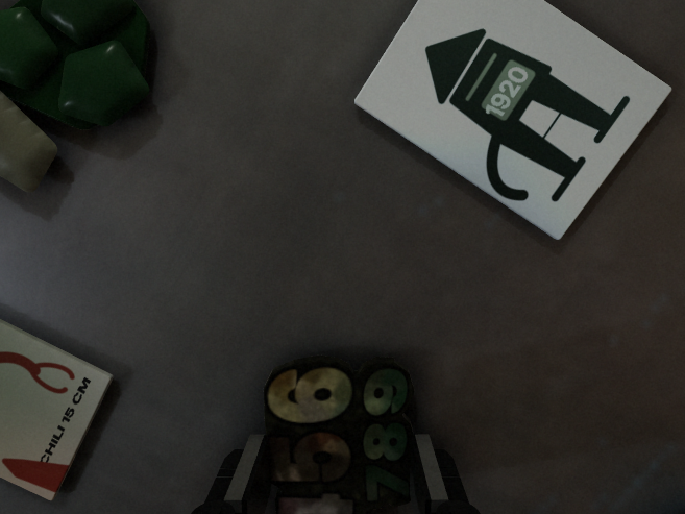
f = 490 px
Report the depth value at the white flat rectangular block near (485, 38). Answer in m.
It's 0.147 metres away.
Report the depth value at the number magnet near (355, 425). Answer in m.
It's 0.171 metres away.
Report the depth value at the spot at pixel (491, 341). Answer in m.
It's 0.170 metres away.
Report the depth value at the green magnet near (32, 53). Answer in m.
It's 0.147 metres away.
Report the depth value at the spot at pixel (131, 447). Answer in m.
It's 0.182 metres away.
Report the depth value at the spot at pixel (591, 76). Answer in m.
It's 0.149 metres away.
